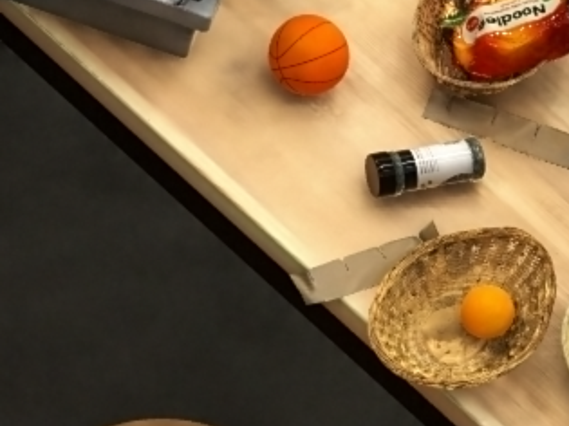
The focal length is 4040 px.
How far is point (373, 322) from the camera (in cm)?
424.3
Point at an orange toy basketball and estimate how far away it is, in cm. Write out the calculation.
Pixel: (320, 47)
Edge pixels: (272, 37), (344, 72)
Size in the image = √((344 - 272)² + (72 - 37)²) = 80 px
True size ≈ 8.8 cm
Depth = focal length · true size / size in the image = 4040 · 8.8 / 80 = 444.4 cm
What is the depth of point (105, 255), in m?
5.492
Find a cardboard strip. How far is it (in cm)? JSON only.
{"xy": [524, 132], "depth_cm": 449.5}
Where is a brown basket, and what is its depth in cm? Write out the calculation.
Pixel: (419, 329)
Edge pixels: (368, 333), (556, 286)
Size in the image = √((556 - 368)² + (333 - 286)²) = 194 px
True size ≈ 21.4 cm
Depth = focal length · true size / size in the image = 4040 · 21.4 / 194 = 445.6 cm
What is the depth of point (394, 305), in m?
4.304
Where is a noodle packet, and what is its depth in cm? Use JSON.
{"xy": [513, 15], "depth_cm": 449.1}
